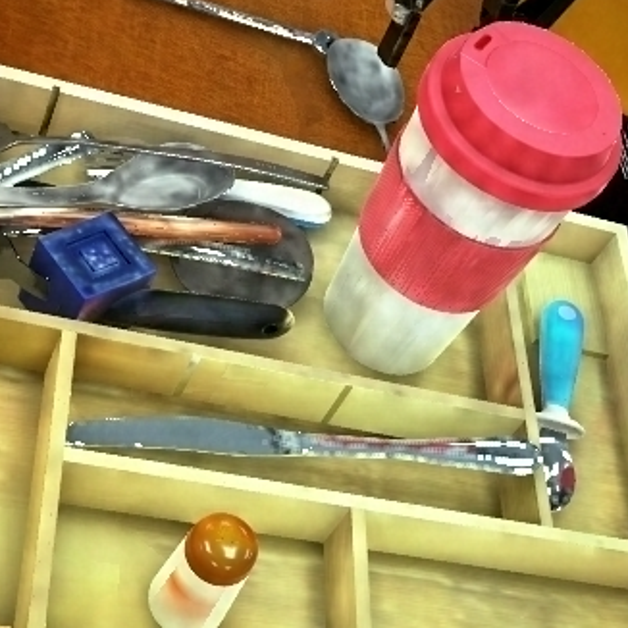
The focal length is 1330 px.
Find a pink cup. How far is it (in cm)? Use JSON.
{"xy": [424, 226], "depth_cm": 59.8}
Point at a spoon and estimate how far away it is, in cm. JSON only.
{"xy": [168, 189], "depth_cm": 67.6}
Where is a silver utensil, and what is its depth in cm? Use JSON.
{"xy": [158, 243], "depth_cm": 64.6}
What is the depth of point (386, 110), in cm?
99.2
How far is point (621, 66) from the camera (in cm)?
205.0
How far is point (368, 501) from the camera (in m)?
0.588
